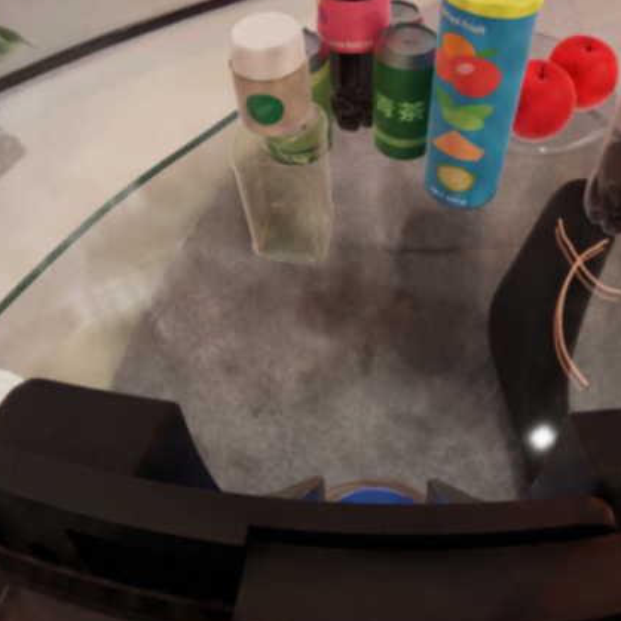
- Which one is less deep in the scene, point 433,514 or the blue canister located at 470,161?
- Point 433,514.
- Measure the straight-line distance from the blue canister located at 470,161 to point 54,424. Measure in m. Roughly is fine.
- 0.40m.
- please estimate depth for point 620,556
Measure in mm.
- 36mm.
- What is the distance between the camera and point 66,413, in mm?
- 52mm.
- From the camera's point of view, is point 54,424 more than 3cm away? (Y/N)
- Y.
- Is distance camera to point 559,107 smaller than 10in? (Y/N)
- N.
